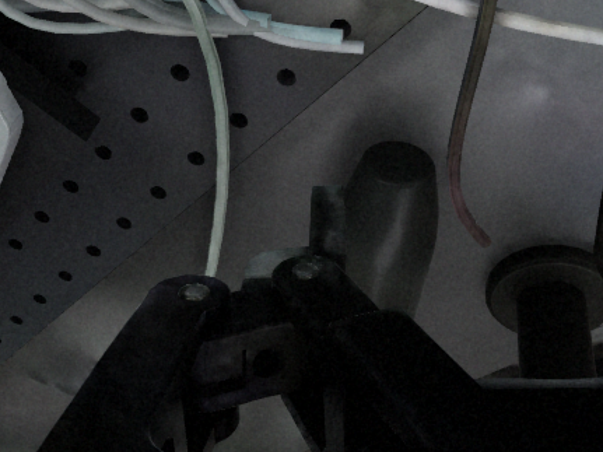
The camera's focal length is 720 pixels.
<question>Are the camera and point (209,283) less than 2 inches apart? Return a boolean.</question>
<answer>False</answer>
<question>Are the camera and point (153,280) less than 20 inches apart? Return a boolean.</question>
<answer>True</answer>
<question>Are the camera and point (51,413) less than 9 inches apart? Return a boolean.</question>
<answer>False</answer>
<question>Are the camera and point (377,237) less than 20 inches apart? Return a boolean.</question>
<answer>True</answer>
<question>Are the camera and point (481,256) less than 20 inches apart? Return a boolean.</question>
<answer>True</answer>
